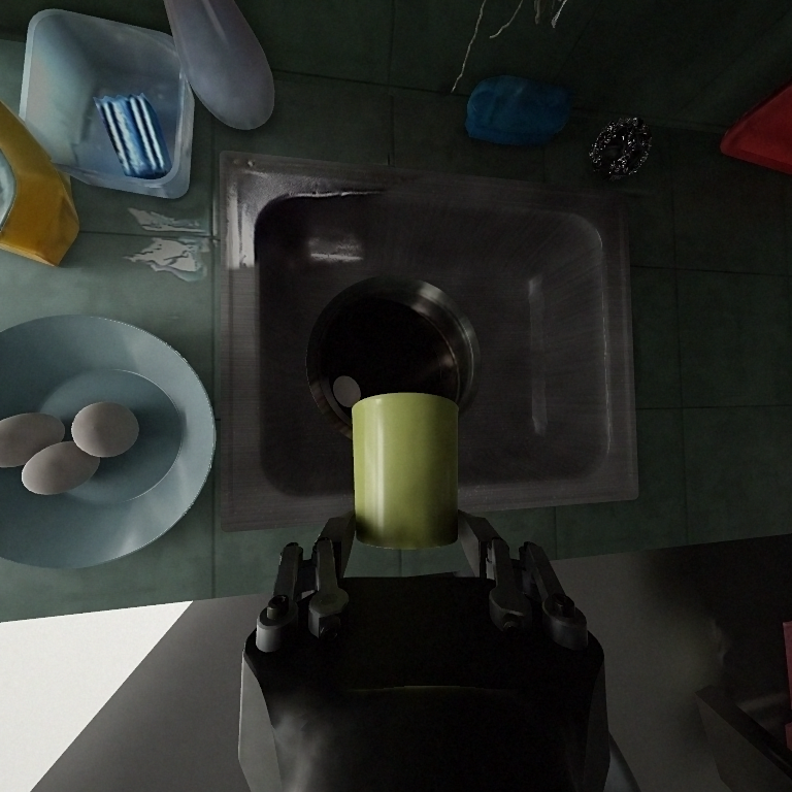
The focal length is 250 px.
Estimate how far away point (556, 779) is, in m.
0.036
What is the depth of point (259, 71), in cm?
25.0
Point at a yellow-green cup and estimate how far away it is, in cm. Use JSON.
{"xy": [402, 502], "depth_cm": 13.8}
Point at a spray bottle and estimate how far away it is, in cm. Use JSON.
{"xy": [216, 56], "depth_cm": 22.7}
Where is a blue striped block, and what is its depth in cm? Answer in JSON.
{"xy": [134, 120], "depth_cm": 25.4}
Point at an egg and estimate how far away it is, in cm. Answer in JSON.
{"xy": [37, 473], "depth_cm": 21.4}
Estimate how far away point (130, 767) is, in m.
1.003
